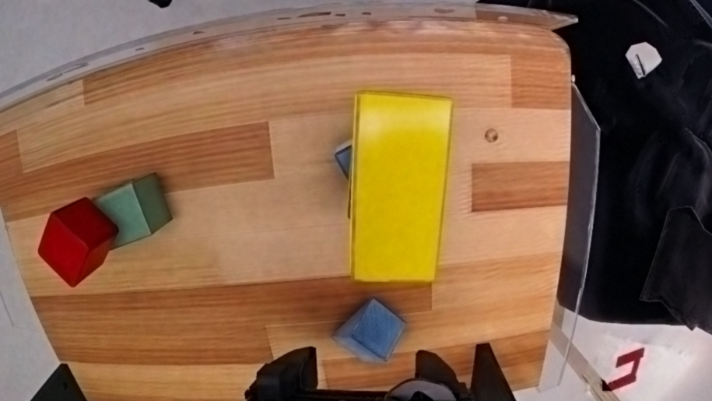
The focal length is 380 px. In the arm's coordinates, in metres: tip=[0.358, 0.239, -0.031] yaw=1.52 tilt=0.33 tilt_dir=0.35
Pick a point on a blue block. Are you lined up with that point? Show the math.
Blue block: pixel (372, 325)
Spot straight below the gripper: (363, 346)
Offset right in the image ~ 0.006 m
Offset up in the image ~ 0.008 m
Image right, in the arm's axes = (cos(yaw), sin(yaw)) = (cos(1.52), sin(1.52)) = (0.051, 0.999)
Image up, in the arm's axes = (-sin(yaw), cos(yaw)) = (-0.999, 0.051)
Move = offset right * image right + offset up * image up = 0.006 * (0.051, 0.999) + 0.008 * (-0.999, 0.051) = (-0.008, 0.006) m
New position = tip + move = (0.358, 0.239) + (-0.008, 0.006) = (0.350, 0.245) m
Length of the move = sqrt((-0.008)**2 + 0.006**2) = 0.010 m
Lined up (within 0.02 m)? 0.010 < 0.02, so yes
